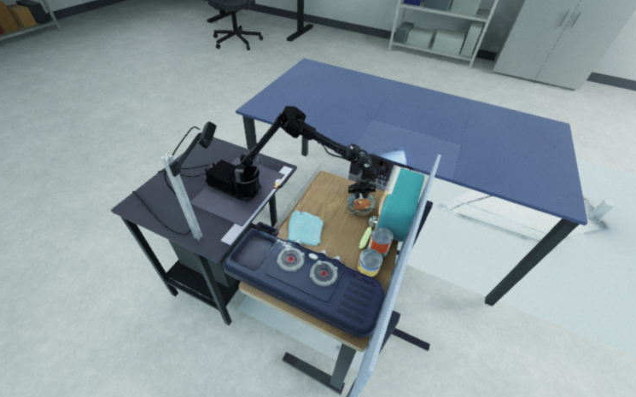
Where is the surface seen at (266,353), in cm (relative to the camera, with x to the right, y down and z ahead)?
(-23.7, 71.5, 142.3)

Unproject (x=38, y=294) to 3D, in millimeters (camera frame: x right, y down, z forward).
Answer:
(-1422, 486, 1564)

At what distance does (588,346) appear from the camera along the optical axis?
1.512 metres

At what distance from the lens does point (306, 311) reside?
0.858 m

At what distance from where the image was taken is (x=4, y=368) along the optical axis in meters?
1.333

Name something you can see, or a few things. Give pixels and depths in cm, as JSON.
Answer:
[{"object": "tomato sauce can", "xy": [379, 239], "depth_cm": 96.0}, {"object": "dark blue toy stove", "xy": [272, 271], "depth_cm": 90.2}, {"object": "blue cloth", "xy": [297, 230], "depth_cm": 105.7}]

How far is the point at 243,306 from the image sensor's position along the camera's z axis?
1.570m

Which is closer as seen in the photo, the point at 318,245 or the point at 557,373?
the point at 318,245

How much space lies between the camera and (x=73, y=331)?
144.8 cm

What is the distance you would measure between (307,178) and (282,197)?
26.3 cm

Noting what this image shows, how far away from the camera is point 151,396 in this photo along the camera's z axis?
1.287m

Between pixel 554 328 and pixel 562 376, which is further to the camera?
pixel 554 328

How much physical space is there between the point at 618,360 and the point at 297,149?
222.0 centimetres

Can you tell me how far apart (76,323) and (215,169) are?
1095mm

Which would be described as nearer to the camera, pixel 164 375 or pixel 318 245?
pixel 318 245

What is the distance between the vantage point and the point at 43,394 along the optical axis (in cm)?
127.4

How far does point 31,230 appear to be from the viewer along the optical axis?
5.985 feet

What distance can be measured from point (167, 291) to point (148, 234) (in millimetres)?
432
